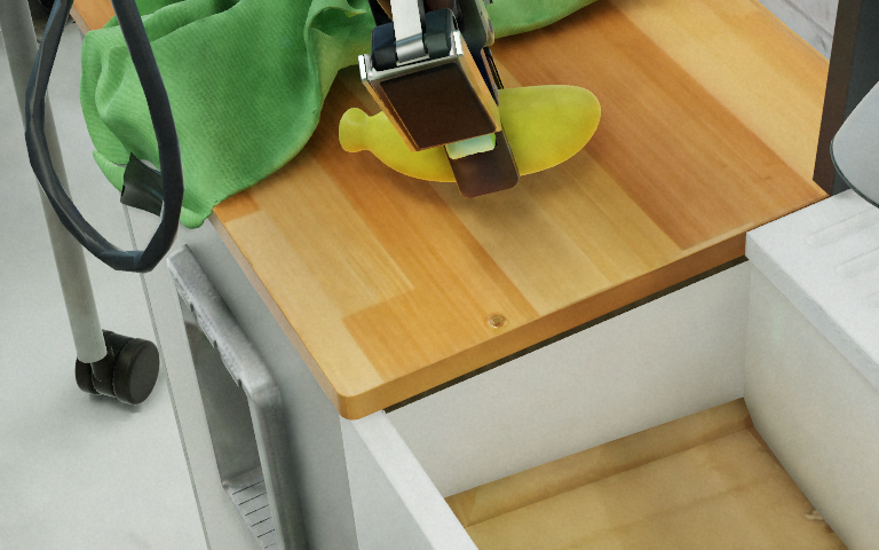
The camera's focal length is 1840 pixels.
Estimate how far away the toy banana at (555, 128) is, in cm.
68.4
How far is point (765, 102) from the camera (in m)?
0.717
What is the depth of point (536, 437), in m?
0.674
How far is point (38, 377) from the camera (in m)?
1.450
